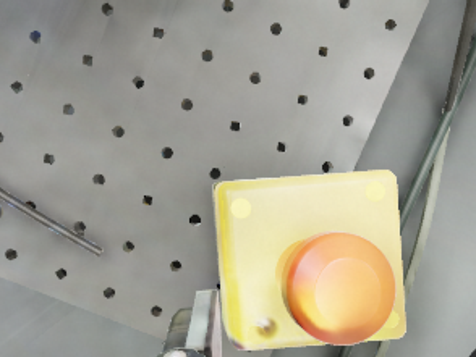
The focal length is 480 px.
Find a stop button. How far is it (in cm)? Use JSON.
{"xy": [331, 235], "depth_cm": 16.1}
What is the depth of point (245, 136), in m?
0.24
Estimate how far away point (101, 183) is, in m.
0.24
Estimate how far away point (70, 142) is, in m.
0.23
